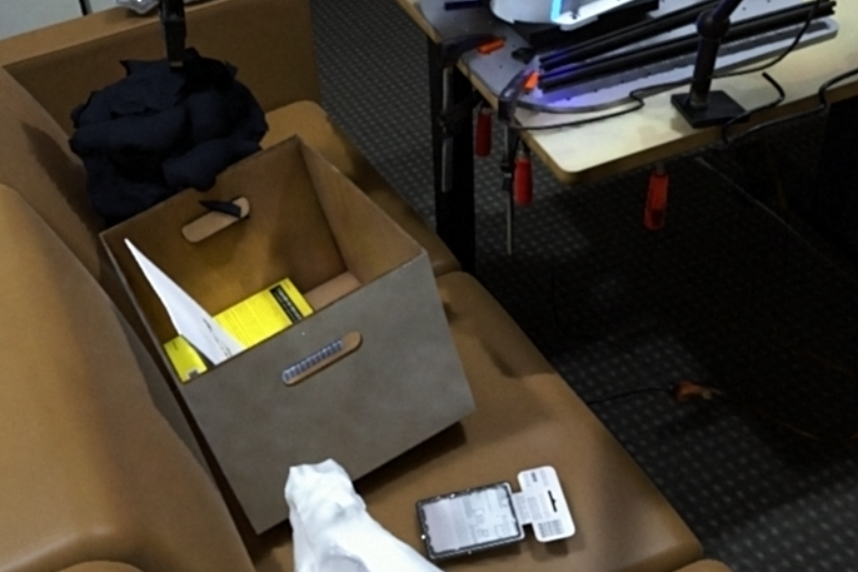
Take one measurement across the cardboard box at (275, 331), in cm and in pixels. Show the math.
Real size ≈ 31.6 cm
Endpoints: (176, 385), (426, 250)
Apparent size = √((426 - 176)² + (385 - 250)²) = 284 px
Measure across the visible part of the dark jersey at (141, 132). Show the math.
Real size ≈ 27.2 cm
Endpoints: (77, 155), (253, 95)
Apparent size = √((253 - 77)² + (155 - 95)²) = 186 px
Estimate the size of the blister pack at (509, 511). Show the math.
Real size ≈ 17.5 cm
Endpoints: (421, 531), (565, 499)
Apparent size = √((565 - 421)² + (531 - 499)²) = 148 px
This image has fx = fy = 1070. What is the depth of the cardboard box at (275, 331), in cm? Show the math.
Distance = focal length × real size / apparent size = 1070 × 31.6 / 284 = 119.1 cm
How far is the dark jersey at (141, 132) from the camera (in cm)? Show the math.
Distance = focal length × real size / apparent size = 1070 × 27.2 / 186 = 156.5 cm
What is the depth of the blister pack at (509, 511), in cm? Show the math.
Distance = focal length × real size / apparent size = 1070 × 17.5 / 148 = 126.5 cm
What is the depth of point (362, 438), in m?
1.288
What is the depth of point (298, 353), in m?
1.189
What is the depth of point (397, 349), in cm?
124.7
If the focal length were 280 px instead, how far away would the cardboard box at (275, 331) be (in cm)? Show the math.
Distance = focal length × real size / apparent size = 280 × 31.6 / 284 = 31.2 cm
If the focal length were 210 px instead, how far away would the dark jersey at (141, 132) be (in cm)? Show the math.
Distance = focal length × real size / apparent size = 210 × 27.2 / 186 = 30.7 cm
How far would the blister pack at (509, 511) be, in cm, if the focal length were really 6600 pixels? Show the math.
Distance = focal length × real size / apparent size = 6600 × 17.5 / 148 = 780.4 cm
